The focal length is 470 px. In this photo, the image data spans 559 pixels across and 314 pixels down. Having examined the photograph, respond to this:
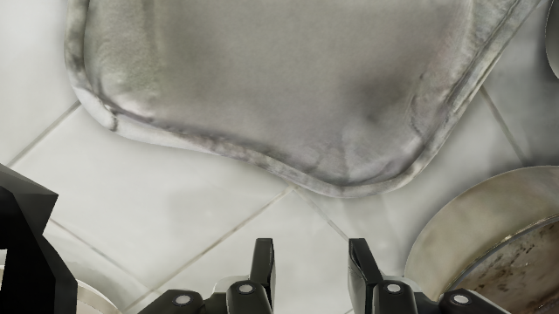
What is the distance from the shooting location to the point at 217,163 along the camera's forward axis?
25.1 centimetres

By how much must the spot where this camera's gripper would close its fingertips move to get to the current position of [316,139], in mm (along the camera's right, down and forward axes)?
(7, -50, 54)

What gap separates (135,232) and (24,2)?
131 mm

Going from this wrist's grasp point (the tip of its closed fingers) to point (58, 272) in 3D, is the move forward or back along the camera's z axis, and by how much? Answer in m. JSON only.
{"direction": "back", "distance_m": 0.166}

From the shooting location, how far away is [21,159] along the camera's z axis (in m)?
0.234

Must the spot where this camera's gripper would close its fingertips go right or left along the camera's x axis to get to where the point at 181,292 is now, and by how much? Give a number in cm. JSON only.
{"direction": "left", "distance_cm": 4.1}

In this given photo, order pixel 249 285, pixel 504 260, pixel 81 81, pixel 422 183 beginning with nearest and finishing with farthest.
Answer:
pixel 249 285, pixel 81 81, pixel 422 183, pixel 504 260

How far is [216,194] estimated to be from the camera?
0.856 feet

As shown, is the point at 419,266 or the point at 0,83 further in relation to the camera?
the point at 419,266

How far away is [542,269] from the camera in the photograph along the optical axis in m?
0.330

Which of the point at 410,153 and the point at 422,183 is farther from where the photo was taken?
the point at 422,183

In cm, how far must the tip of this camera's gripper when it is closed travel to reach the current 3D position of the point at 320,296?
13.7

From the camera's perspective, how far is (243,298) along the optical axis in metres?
0.136

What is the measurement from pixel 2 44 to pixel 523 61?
0.253m

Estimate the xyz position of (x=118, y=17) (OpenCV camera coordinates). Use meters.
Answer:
(-0.068, -0.059, 0.198)

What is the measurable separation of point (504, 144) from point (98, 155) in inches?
8.90

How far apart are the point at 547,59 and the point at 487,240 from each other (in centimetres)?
10.1

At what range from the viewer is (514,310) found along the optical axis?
34.9 centimetres

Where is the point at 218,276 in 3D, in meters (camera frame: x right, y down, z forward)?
(-0.038, 0.074, 0.292)

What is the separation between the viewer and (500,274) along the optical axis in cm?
32.6

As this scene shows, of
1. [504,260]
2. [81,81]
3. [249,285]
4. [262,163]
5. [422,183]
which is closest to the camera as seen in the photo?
[249,285]

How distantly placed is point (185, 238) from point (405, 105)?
0.474 feet

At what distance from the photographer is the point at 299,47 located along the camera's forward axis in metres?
0.216

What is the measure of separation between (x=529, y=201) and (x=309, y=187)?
11.6 cm

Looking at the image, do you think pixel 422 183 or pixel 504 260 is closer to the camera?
pixel 422 183

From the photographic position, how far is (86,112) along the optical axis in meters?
0.226

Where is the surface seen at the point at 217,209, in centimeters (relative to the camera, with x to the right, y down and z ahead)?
(-3.6, 3.0, 26.6)
